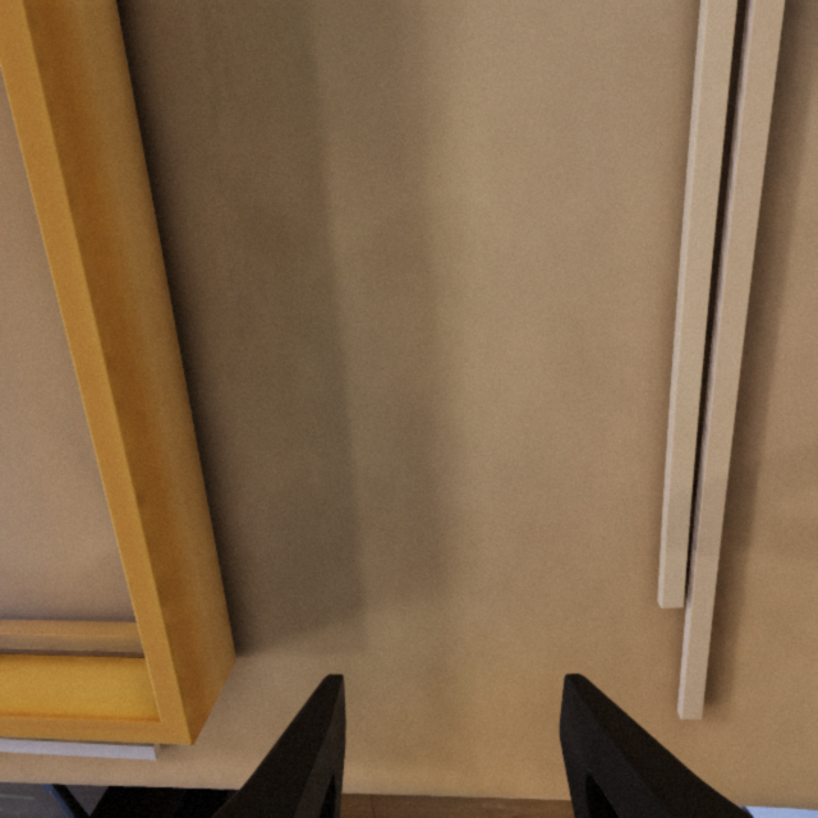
lateral correction for the long strip at [716, 454]: 0.07 m to the right
the long strip at [716, 454] ahead of fingertips along the tool axis: 0.04 m
the spot at [120, 529] gripper-relative location: 0.07 m to the left, 0.02 m up, 0.03 m forward
lateral gap from the gripper to the spot at [178, 194]: 0.06 m to the left
the spot at [178, 194] depth along approach from the gripper tips: 0.06 m
